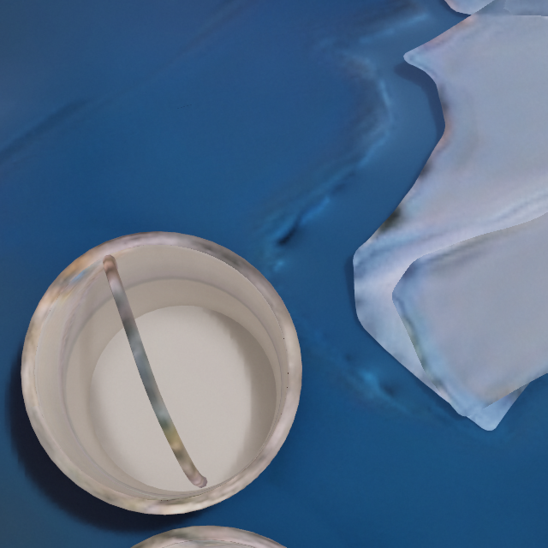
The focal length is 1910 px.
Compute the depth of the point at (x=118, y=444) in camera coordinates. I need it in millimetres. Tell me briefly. Approximately 527 millimetres.
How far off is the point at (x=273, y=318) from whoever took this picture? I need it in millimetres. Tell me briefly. Roughly 475 millimetres.
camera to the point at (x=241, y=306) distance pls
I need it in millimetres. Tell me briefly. Maybe 508 millimetres.
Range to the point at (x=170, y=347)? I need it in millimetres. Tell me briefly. Its depth is about 532 millimetres.
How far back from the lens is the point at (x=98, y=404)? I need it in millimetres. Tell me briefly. The camera is 529 millimetres from the point at (x=98, y=404).
